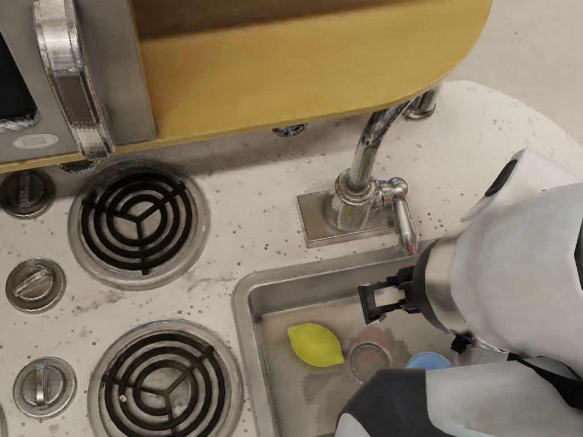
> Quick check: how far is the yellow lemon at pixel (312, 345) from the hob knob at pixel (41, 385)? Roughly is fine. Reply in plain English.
The yellow lemon at pixel (312, 345) and the hob knob at pixel (41, 385) are 10 in apart.
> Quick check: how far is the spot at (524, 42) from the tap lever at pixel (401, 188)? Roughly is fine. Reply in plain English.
The spot at (524, 42) and the tap lever at pixel (401, 188) are 40 in apart.
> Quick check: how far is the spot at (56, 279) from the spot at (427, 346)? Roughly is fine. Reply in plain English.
The spot at (56, 279) and the spot at (427, 346) are 15 in apart.
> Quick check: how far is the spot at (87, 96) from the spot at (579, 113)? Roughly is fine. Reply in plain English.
The spot at (87, 96) and the spot at (579, 113) are 52 in apart.
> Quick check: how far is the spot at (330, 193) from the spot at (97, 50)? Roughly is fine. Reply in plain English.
The spot at (330, 193) and the spot at (97, 50) are 13 in apart.
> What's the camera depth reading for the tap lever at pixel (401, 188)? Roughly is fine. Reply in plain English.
The camera depth at the tap lever at pixel (401, 188) is 25 in.
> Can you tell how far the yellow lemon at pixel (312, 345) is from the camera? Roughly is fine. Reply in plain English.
Along the camera's viewing axis, the yellow lemon at pixel (312, 345) is 26 in out.
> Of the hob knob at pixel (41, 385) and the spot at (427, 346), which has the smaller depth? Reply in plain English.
Measured from the camera, the closer of the hob knob at pixel (41, 385) and the spot at (427, 346) is the hob knob at pixel (41, 385).
